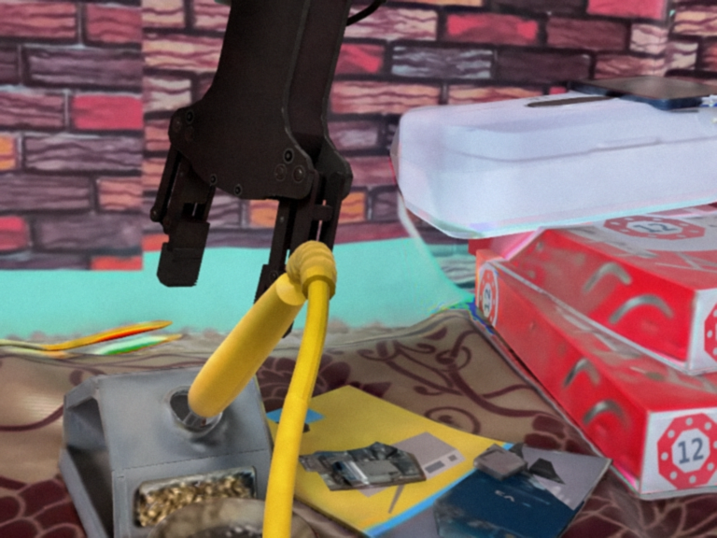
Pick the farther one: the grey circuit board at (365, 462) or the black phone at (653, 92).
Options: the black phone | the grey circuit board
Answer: the black phone
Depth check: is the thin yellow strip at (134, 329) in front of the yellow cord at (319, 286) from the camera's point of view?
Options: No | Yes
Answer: No
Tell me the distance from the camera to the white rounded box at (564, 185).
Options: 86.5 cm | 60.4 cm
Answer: 60.4 cm
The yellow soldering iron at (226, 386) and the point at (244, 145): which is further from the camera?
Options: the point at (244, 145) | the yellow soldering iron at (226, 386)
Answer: the point at (244, 145)
